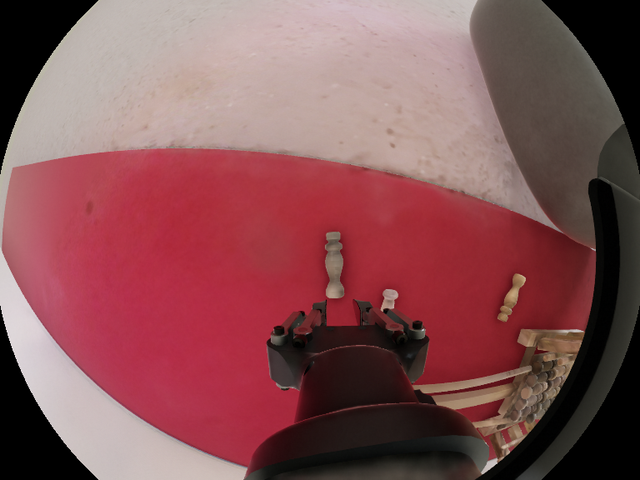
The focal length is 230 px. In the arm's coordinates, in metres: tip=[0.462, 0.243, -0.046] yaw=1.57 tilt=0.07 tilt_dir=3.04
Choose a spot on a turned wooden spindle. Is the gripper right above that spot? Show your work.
Turned wooden spindle: pixel (333, 265)
Where the gripper would land: (338, 294)
Error right in the picture ≈ -0.005 m
Error up in the picture ≈ 0.037 m
Picture right, in the arm's axes = (cos(yaw), sin(yaw)) = (cos(1.57), sin(1.57)) = (0.001, 1.000)
Picture up, in the arm's axes = (-sin(yaw), cos(yaw)) = (-1.000, 0.001)
Move = error right × picture right + error up × picture up = -0.005 × (0.001, 1.000) + 0.037 × (-1.000, 0.001) = (-0.037, -0.005) m
Target = tip + move = (0.462, 0.243) + (-0.037, -0.005) = (0.425, 0.238) m
Length of the move = √((-0.037)² + (-0.005)²) = 0.037 m
Lined up (within 0.02 m)? 0.037 ≥ 0.02, so no
